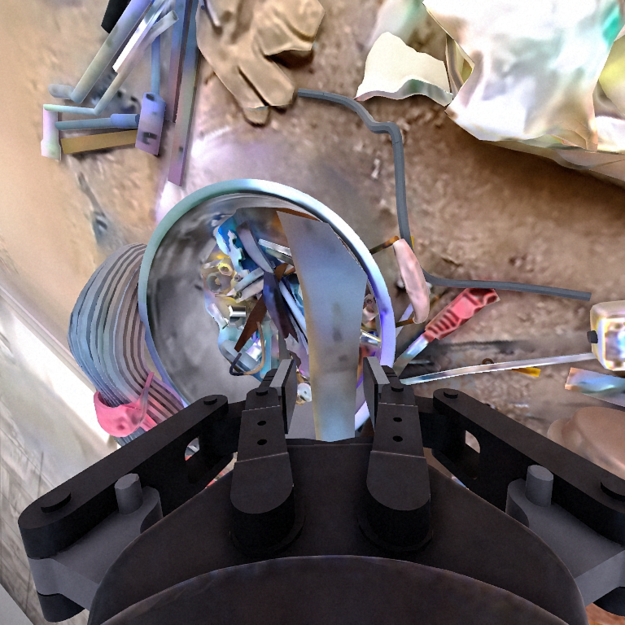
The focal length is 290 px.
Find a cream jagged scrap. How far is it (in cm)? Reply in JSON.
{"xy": [398, 59], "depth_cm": 31.3}
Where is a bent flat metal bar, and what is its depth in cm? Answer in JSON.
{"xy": [334, 300], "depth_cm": 14.3}
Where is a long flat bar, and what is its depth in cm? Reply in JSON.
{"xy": [183, 124], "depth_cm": 43.3}
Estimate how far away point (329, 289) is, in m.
0.14
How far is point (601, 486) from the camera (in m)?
0.06
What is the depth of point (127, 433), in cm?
31.8
